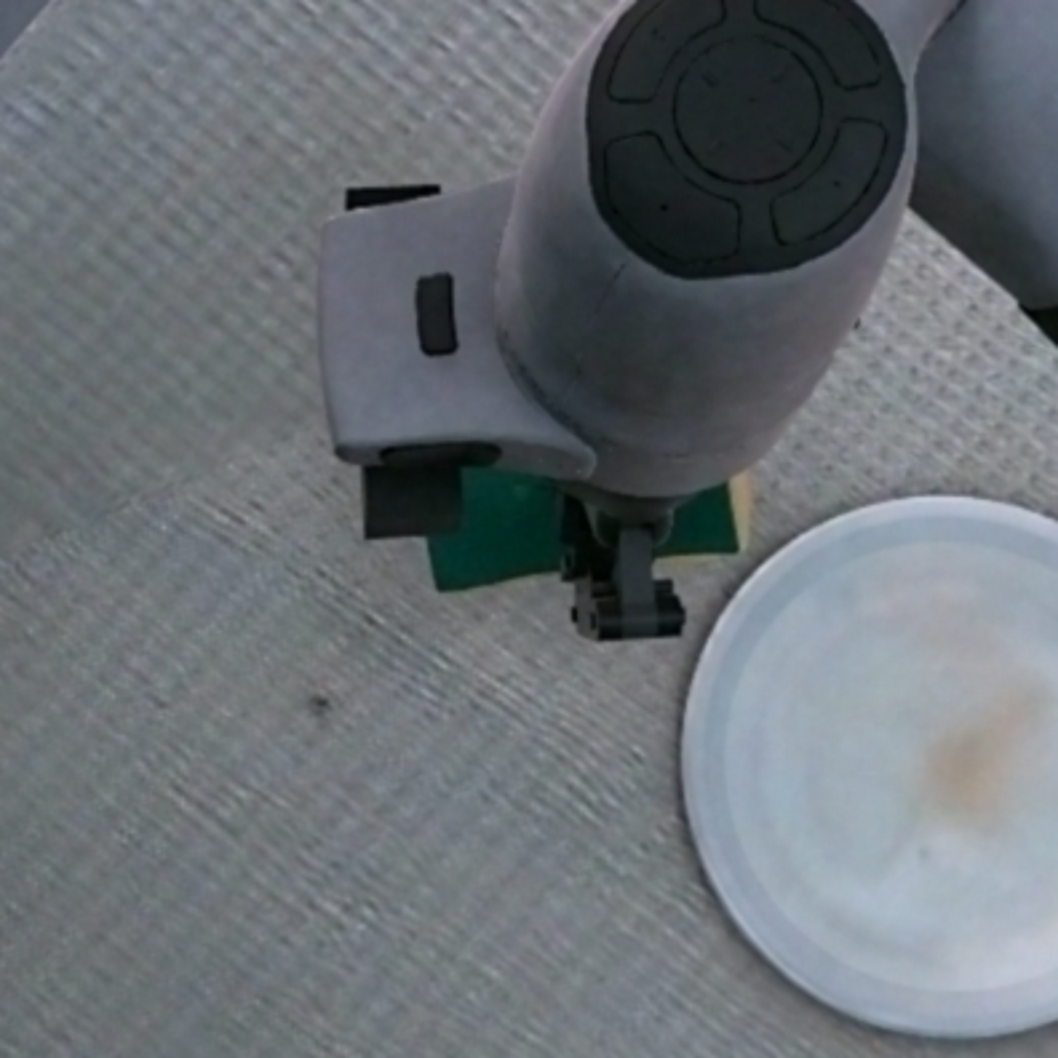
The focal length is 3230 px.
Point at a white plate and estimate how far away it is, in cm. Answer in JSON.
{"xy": [987, 752], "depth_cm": 106.3}
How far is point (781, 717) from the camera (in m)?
1.064
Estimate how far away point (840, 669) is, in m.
1.069
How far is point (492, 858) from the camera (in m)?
1.049
